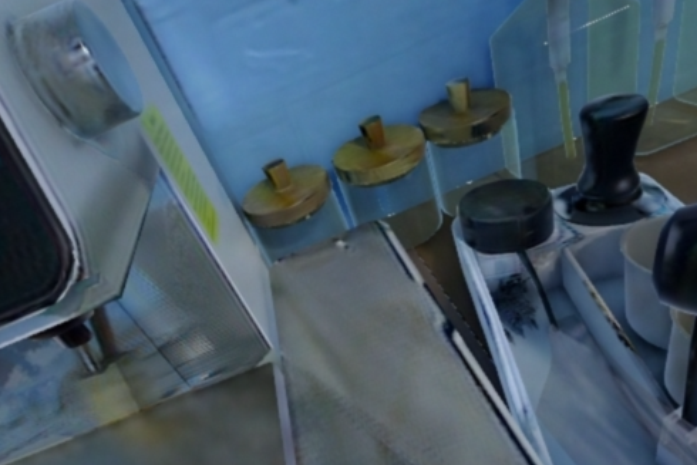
### what is distance between the black coffee leveller near (499, 229) and the jar lid near (276, 198)
Say it as you would aloud.
twenty centimetres

### The jar lid near (276, 198), length end to end? Say it as you would aloud.
nine centimetres

### How far back from the lens is the jar lid near (276, 198)? Say it as you would aloud.
forty-one centimetres

